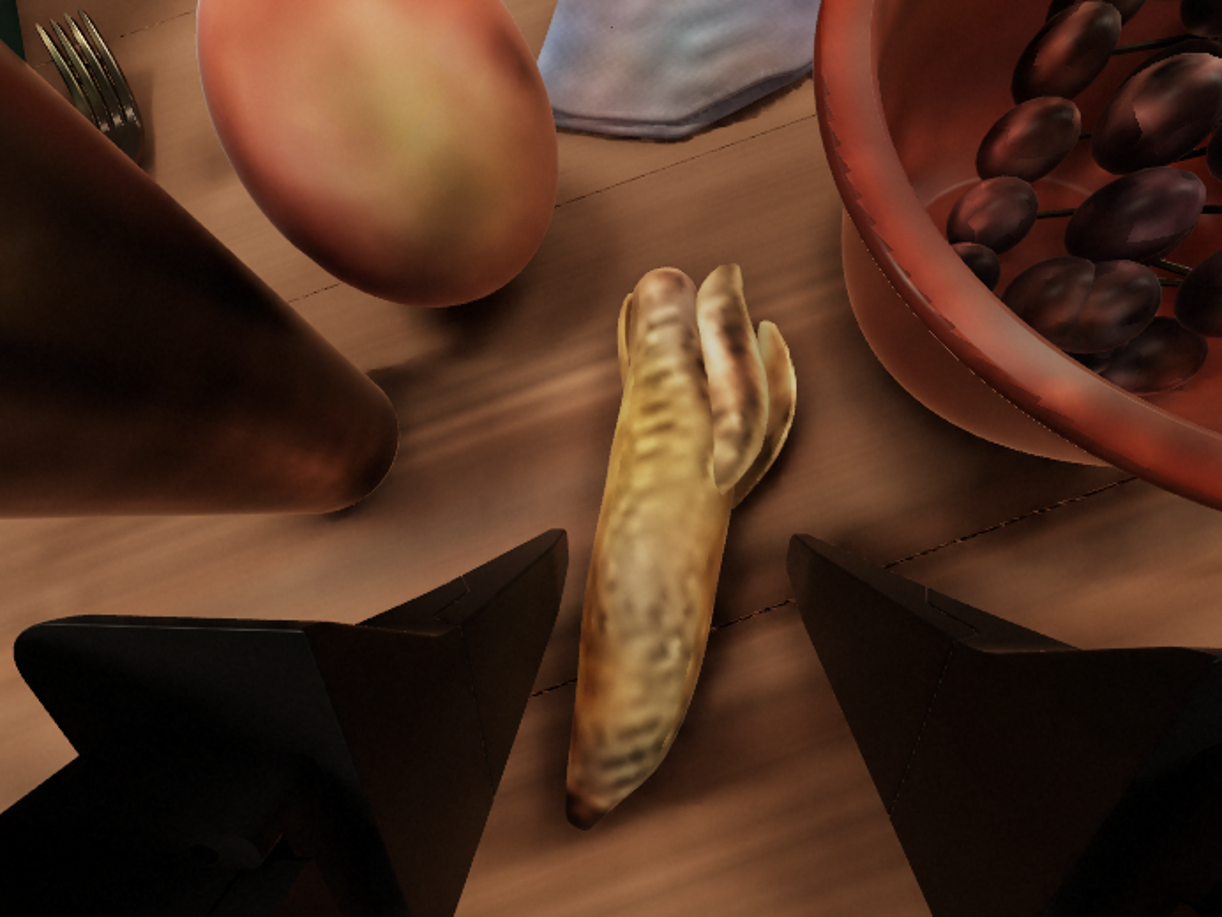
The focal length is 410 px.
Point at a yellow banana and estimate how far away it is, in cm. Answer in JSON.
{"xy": [648, 605], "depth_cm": 9.1}
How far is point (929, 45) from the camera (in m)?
0.104
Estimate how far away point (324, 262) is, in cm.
10.1
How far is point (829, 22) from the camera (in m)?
0.074
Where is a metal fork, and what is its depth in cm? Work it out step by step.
Location: (92, 92)
Edge pixels: (73, 100), (123, 74)
Apparent size = sqrt((123 - 73)^2 + (100 - 74)^2) = 56 px
True size ≈ 2.3 cm
Distance from the camera = focal length * true size / apparent size = 410 * 2.3 / 56 = 16.8 cm
